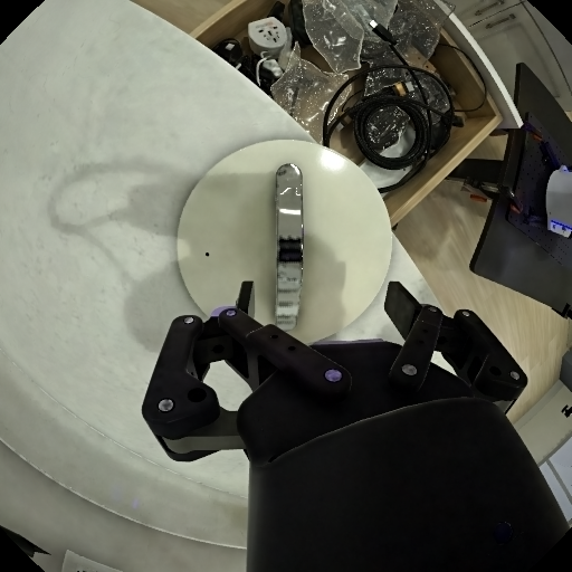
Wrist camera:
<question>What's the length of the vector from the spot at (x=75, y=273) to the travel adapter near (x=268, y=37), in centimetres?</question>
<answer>41.9</answer>
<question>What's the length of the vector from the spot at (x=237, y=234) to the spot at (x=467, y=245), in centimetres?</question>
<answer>155.4</answer>
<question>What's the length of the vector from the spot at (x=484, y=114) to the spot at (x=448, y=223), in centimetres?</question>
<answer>106.0</answer>
